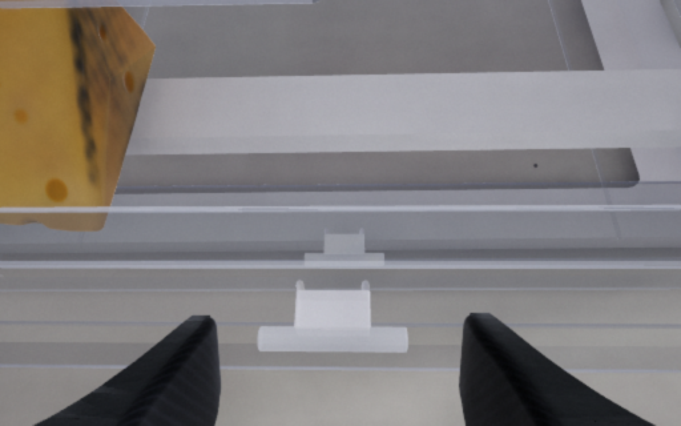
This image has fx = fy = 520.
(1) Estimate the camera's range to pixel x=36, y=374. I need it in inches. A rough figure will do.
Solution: Approx. 8 inches
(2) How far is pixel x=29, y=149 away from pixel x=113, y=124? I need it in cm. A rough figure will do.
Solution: Approx. 2 centimetres
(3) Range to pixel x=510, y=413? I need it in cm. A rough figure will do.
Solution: Approx. 8 centimetres
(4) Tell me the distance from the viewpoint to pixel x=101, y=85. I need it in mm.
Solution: Approx. 138 millimetres
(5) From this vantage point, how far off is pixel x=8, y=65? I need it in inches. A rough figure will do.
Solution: Approx. 5 inches
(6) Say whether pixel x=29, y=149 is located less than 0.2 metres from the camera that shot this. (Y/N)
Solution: Y
